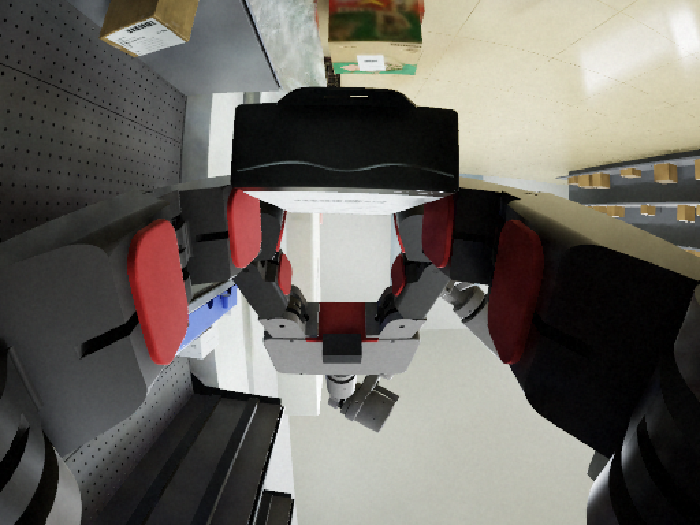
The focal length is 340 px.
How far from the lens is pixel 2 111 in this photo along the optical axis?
0.245 metres

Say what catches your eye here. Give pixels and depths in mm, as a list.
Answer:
- flat black box (309, 172): 113 mm

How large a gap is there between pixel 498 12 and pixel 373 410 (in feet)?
5.346

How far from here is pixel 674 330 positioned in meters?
0.038

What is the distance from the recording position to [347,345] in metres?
0.337

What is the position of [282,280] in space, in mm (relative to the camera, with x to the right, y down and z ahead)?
(-58, 16, 285)

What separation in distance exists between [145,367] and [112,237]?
0.099 feet

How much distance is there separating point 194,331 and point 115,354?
30.2 cm

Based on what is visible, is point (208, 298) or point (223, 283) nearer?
point (208, 298)

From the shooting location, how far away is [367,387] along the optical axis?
559 millimetres

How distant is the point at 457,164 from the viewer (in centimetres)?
11.3

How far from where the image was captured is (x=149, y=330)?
66 mm

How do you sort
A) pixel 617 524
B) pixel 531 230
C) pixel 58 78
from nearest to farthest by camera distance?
pixel 617 524, pixel 531 230, pixel 58 78

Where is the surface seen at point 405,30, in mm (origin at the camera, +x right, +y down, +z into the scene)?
(212, -889, 1084)

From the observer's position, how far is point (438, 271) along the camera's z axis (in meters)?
0.264

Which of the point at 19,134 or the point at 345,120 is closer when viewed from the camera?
the point at 345,120

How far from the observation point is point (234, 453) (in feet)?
2.177
